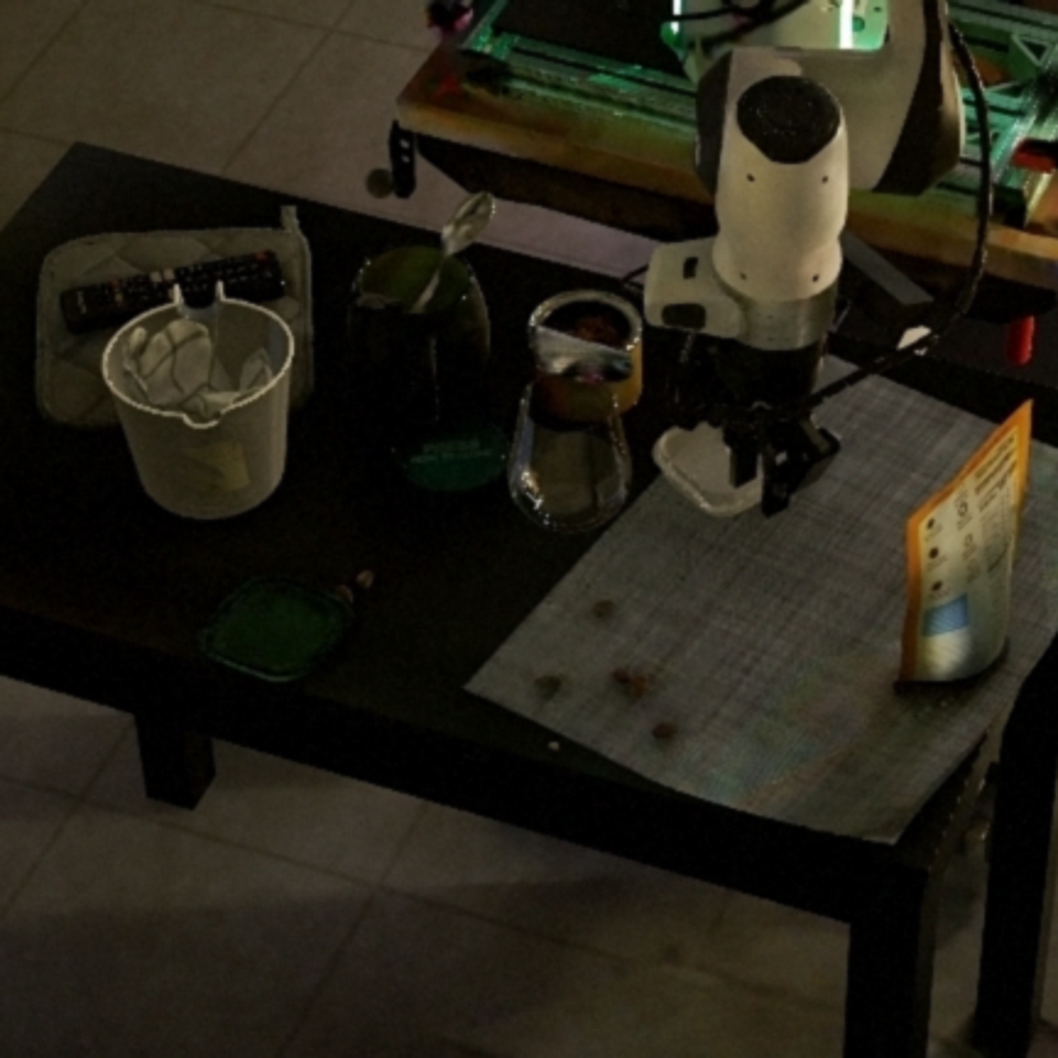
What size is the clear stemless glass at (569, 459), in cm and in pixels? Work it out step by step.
True size ≈ 11.7 cm
Edges: (569, 370), (569, 531)
Apparent size = 531 − 370 = 161 px
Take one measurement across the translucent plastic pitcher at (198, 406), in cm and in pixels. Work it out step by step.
True size ≈ 15.4 cm
Edges: (198, 311), (198, 518)
Apparent size = 518 − 311 = 207 px
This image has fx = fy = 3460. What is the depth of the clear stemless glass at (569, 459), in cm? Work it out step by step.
Distance = focal length × true size / apparent size = 3460 × 11.7 / 161 = 251.4 cm
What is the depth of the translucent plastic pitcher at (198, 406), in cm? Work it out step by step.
Distance = focal length × true size / apparent size = 3460 × 15.4 / 207 = 257.4 cm
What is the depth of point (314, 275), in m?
2.736
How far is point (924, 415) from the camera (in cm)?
263.2
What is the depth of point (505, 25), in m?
2.931
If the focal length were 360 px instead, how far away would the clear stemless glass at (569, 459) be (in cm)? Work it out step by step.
Distance = focal length × true size / apparent size = 360 × 11.7 / 161 = 26.2 cm
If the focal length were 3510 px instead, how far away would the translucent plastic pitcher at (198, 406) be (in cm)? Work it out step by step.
Distance = focal length × true size / apparent size = 3510 × 15.4 / 207 = 261.1 cm
